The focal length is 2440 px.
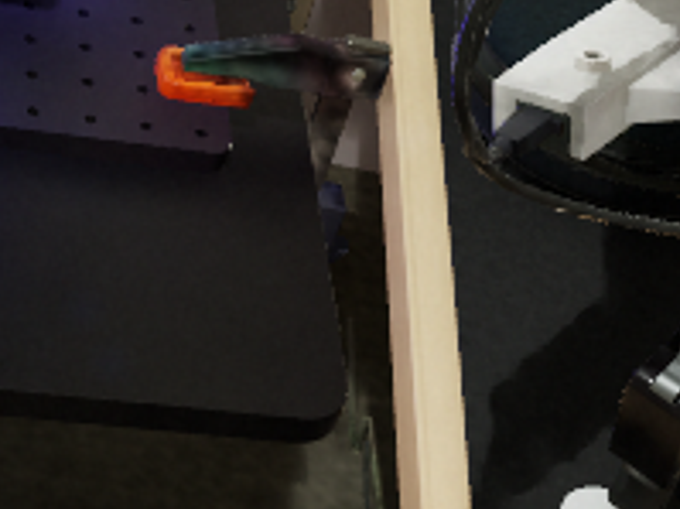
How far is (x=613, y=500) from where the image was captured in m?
0.956

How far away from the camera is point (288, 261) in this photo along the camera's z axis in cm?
108.8

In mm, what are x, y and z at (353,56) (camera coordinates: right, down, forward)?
(6, -92, 1135)

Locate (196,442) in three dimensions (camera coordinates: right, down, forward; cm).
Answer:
(-11.5, 15.2, 200.5)

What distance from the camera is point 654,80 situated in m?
0.851

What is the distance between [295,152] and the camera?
114.5 centimetres

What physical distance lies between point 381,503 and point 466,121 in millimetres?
1278

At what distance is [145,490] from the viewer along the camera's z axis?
1.952 meters

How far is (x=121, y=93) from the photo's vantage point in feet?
3.673

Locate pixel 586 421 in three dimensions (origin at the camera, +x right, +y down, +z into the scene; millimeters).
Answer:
(102, 70, 1009)

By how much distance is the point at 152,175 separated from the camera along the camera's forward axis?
1.104 metres

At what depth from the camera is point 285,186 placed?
3.690 ft

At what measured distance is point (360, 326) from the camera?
7.098 ft
